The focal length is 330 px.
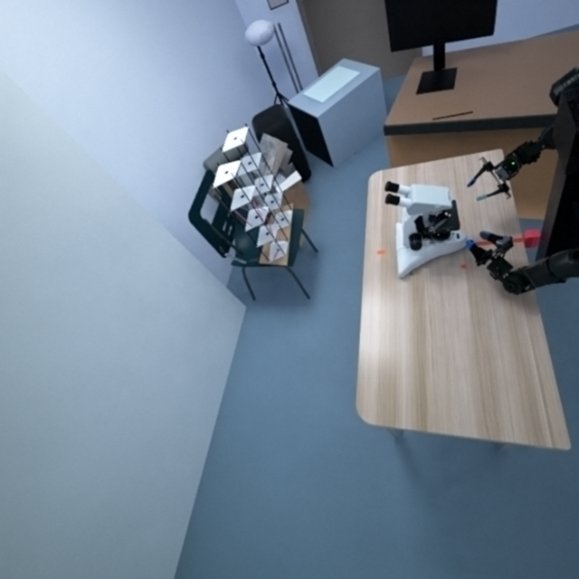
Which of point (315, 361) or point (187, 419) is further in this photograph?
point (315, 361)

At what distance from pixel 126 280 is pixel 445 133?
5.868 ft

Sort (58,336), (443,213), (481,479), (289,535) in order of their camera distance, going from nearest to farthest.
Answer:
1. (443,213)
2. (58,336)
3. (481,479)
4. (289,535)

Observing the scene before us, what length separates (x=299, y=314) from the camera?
2.28 m

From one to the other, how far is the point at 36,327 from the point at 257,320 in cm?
137.9

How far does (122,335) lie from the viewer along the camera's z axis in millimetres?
1510

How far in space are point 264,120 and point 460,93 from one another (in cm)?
139.6

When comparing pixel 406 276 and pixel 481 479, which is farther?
pixel 481 479

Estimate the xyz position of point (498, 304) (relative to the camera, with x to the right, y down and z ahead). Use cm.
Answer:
(70.8, 5.0, 111.9)

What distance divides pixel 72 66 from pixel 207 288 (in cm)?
128.4

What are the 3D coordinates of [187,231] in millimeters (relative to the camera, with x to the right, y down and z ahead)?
(-703, -403, 2284)

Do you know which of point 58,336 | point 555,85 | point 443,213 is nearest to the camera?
point 555,85

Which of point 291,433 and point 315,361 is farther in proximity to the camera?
point 315,361

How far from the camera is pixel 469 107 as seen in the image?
164.2 cm

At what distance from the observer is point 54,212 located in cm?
126.0

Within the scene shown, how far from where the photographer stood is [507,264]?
3.454 ft

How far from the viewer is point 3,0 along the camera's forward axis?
1338 mm

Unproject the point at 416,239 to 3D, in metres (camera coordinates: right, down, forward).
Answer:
(0.458, -0.181, 1.193)

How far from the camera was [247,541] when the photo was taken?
5.564ft

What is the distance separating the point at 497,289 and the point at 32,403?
167.8 cm

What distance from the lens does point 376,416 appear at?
108.4cm

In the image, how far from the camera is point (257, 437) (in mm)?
1952

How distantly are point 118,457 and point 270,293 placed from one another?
54.11 inches
